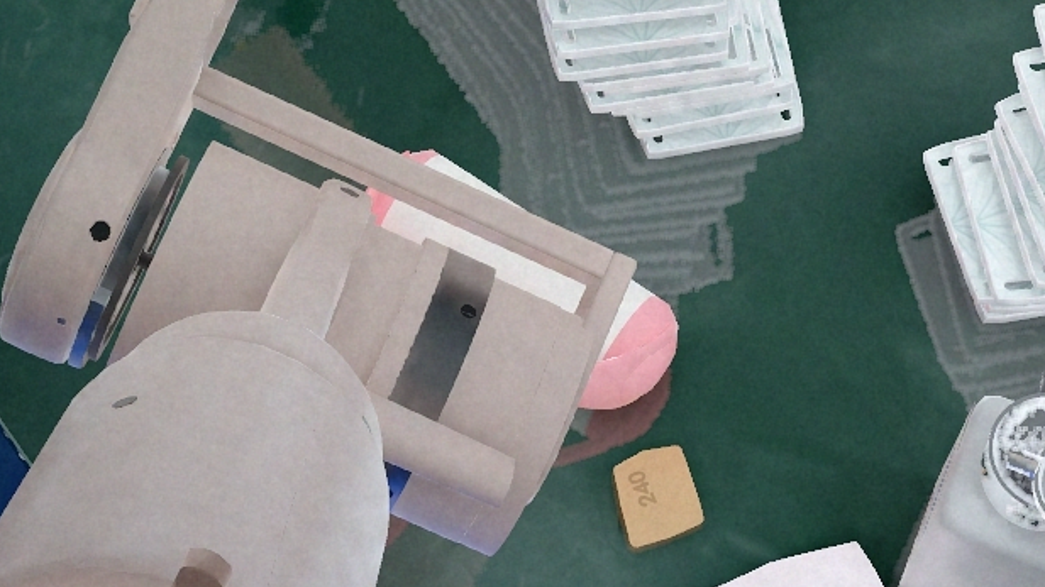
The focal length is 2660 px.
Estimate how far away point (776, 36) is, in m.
1.065
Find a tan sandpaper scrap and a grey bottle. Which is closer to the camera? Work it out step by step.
Tan sandpaper scrap: at (669, 498), depth: about 100.4 cm
Grey bottle: at (993, 537), depth: about 89.5 cm
Comparison: 89.5 < 100.4
Closer to the camera: grey bottle
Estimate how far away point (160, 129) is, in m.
0.650
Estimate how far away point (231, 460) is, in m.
0.486
